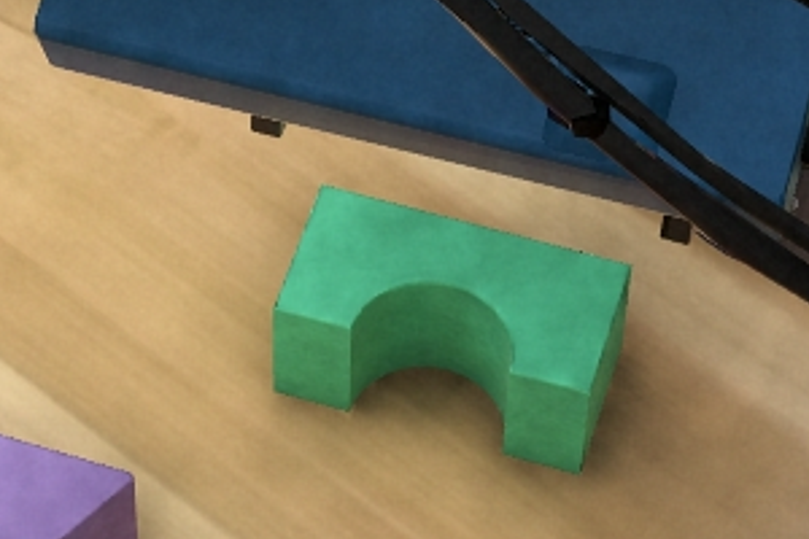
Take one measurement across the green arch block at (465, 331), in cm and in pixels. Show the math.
Actual size ≈ 7.6 cm
Edges: (283, 282), (612, 372)
Size in pixels = sqrt((612 - 283)^2 + (372 - 282)^2) = 341 px
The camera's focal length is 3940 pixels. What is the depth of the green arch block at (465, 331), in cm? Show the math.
Distance from the camera = focal length * actual size / size in pixels = 3940 * 7.6 / 341 = 87.8 cm
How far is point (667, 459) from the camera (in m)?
0.899
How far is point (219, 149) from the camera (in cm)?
95.1
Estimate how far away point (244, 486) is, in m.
0.898
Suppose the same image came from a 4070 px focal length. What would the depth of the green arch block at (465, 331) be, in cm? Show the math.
Distance from the camera = focal length * actual size / size in pixels = 4070 * 7.6 / 341 = 90.7 cm
